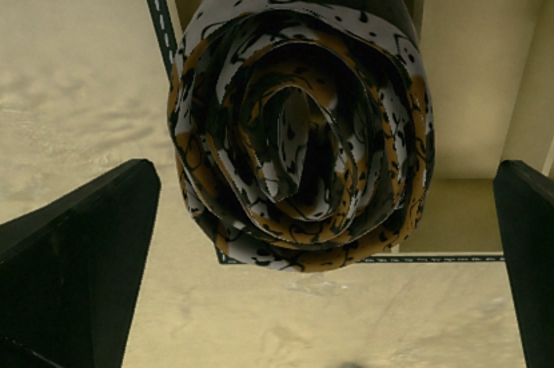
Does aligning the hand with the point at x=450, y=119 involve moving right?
yes
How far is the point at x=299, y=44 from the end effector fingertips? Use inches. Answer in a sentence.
The point at x=299, y=44 is located 1 in from the end effector's fingertips.
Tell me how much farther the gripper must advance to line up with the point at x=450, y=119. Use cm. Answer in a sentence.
Projected onto the approach axis, the distance from the fingertips to the point at x=450, y=119 comes to 7 cm.
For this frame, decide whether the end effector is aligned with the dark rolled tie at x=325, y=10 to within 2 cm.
no
